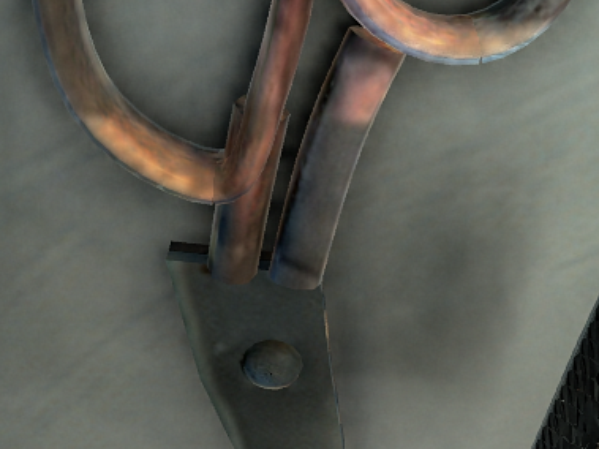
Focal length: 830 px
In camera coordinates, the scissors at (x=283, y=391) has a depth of 15.2 cm.
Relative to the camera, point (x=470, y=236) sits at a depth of 14.0 cm.
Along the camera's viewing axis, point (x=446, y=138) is 13.1 cm out.
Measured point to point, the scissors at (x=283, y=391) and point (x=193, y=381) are 1.9 cm apart.
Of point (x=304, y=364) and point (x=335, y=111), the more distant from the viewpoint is point (x=304, y=364).
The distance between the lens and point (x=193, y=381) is 15.9 cm.
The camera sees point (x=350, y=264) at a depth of 14.4 cm.
